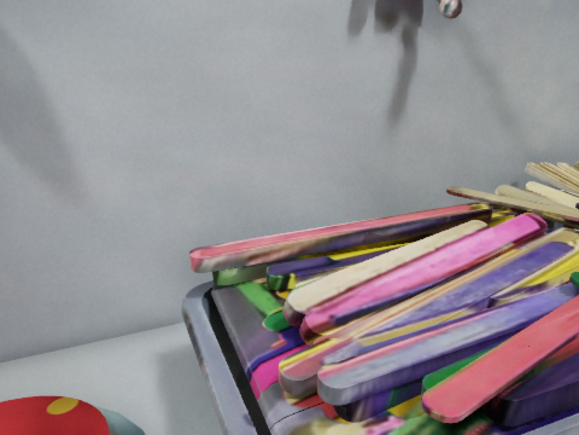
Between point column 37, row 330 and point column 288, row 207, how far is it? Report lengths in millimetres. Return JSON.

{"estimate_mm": 125}

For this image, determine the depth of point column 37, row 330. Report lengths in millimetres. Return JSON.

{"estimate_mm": 229}

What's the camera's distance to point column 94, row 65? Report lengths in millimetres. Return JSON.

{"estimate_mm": 201}

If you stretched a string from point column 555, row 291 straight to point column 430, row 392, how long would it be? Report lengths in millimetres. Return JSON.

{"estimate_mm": 72}

